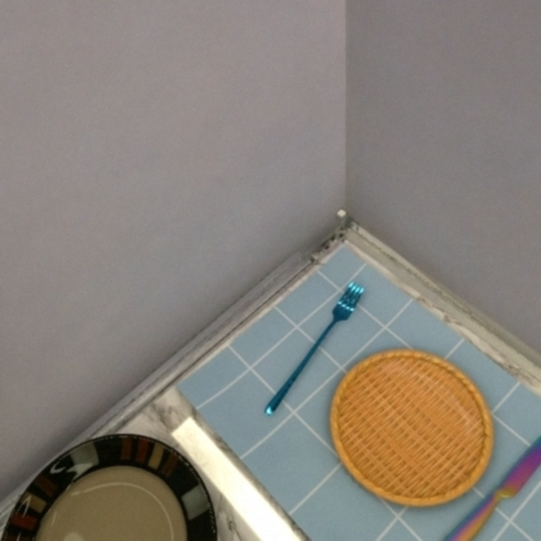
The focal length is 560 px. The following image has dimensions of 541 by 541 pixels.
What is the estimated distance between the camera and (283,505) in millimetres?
621

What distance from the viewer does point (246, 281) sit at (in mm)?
805

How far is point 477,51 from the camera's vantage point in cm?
50.9

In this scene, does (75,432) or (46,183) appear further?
(75,432)

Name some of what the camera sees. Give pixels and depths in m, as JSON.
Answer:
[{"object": "blue fork", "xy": [341, 315], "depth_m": 0.752}]

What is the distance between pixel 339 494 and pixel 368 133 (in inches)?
17.09

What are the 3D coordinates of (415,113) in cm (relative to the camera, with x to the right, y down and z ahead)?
(16.0, -17.3, 62.0)

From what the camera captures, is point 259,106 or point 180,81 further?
point 259,106

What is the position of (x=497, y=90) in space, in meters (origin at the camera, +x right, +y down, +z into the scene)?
(0.208, -0.166, 0.516)

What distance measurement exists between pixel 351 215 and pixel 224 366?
0.313 metres

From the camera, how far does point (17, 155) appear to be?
44.9 cm

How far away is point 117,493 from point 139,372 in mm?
178

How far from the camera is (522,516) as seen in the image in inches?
23.59

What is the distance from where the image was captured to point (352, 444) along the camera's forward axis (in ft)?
2.122

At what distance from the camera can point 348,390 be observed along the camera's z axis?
0.679 meters

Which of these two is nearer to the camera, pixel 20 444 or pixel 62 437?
pixel 20 444

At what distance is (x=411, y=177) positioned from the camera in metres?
0.692

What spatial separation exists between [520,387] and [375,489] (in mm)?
218
